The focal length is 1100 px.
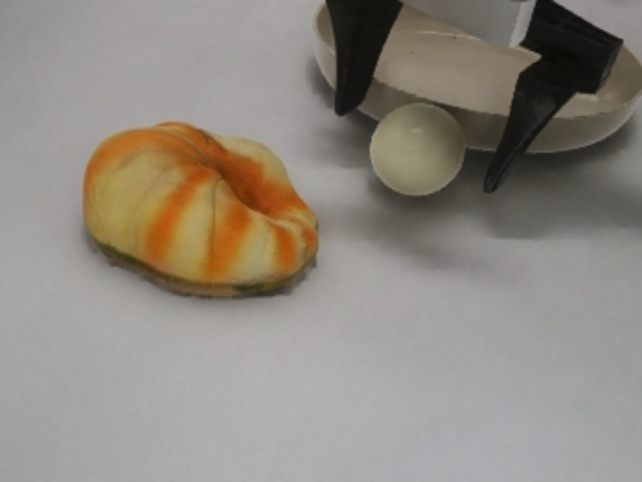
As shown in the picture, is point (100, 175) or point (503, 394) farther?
point (100, 175)

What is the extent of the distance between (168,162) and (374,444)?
154 mm

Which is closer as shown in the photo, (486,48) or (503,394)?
(503,394)

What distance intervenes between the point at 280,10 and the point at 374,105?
0.194 meters

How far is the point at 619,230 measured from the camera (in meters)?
0.566

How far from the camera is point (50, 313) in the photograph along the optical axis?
17.53 inches

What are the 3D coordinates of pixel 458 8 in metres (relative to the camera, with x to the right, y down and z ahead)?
(0.055, -0.092, 0.434)

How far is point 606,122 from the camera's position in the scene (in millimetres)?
616

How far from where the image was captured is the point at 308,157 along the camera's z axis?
591mm

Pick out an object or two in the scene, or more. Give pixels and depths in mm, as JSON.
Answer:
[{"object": "yellow orange bread", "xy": [155, 225], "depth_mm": 459}, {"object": "egg", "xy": [400, 151], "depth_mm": 537}]

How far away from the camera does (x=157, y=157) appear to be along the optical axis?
1.547ft

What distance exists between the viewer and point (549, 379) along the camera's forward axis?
0.451 m

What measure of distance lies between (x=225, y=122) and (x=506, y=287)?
0.647 ft

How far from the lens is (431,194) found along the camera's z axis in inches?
22.57

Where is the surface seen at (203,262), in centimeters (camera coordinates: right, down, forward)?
(-4.9, 0.9, 45.7)

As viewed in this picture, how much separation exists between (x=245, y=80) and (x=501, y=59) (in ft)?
0.606

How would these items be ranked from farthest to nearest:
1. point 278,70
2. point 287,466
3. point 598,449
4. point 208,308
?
point 278,70
point 208,308
point 598,449
point 287,466

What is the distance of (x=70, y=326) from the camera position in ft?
1.443
